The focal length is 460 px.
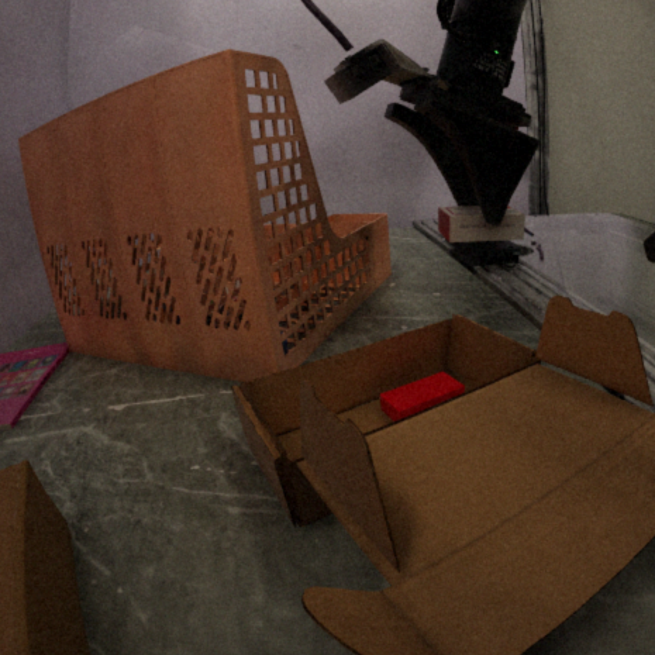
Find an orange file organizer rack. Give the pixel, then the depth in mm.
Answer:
(181, 152), 334 mm

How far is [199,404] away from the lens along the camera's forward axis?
1.243ft

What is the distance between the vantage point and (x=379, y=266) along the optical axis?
0.60 m

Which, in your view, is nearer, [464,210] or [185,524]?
[185,524]

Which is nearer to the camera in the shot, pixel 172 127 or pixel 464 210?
pixel 172 127

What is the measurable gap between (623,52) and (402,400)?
1.26 metres

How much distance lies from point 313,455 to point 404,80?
0.968ft

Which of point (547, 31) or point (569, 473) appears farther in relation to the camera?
point (547, 31)

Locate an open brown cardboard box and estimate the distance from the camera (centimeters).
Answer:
(451,510), 16.7 centimeters

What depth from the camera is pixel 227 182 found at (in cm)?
32.7

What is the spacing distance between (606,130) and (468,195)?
97.4cm

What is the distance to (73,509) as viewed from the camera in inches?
10.49

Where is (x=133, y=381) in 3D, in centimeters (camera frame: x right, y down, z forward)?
(-19.9, 5.3, 43.5)

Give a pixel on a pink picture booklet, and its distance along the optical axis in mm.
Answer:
(4, 406), 398 mm

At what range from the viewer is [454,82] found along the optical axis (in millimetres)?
289

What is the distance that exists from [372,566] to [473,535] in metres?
0.08

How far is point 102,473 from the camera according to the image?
0.988ft

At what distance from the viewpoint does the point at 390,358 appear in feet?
1.13

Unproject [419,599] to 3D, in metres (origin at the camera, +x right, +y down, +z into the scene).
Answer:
(0.028, 0.089, 0.128)

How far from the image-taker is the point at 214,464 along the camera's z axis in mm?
303
